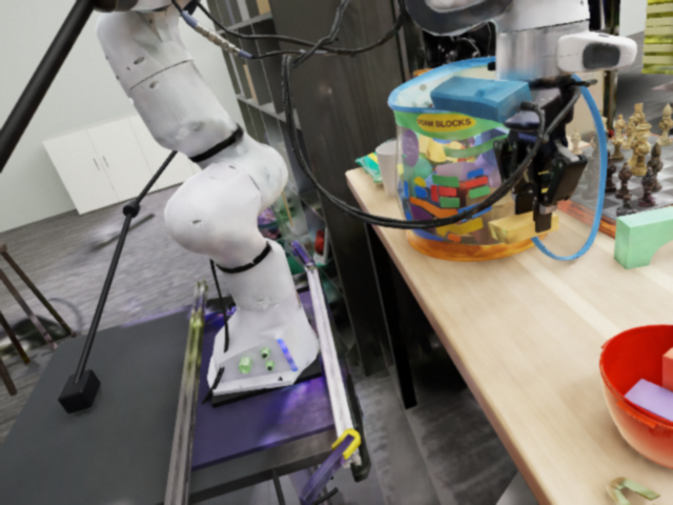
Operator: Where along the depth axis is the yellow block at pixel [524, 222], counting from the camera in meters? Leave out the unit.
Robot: 0.553
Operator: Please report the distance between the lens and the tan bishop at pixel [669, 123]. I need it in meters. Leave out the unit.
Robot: 0.993
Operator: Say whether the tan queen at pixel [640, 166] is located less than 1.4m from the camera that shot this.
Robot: yes
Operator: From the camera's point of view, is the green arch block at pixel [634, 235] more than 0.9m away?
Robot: no
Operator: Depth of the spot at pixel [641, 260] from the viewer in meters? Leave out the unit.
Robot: 0.699
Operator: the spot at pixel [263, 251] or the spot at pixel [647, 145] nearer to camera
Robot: spot at pixel [263, 251]
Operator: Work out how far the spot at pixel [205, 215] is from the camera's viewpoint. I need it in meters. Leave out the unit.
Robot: 0.630
